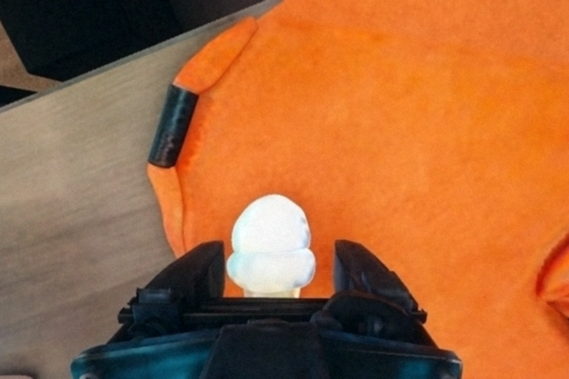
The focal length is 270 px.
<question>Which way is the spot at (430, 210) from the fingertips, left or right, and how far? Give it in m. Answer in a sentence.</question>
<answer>Relative to the jaws, the side-to-side position of the spot at (430, 210) is 0.083 metres right.</answer>
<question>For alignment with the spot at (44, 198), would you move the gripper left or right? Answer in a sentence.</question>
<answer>The side of the gripper that the spot at (44, 198) is on is the left.</answer>
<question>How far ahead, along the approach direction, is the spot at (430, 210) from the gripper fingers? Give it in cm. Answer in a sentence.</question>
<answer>Looking down the gripper's axis, the fingertips are behind the spot at (430, 210) by 1.9 centimetres.</answer>
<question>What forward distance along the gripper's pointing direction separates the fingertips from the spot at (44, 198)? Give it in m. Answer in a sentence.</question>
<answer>In the pointing direction, the distance still to close between the jaws and the spot at (44, 198) is 0.019 metres.</answer>
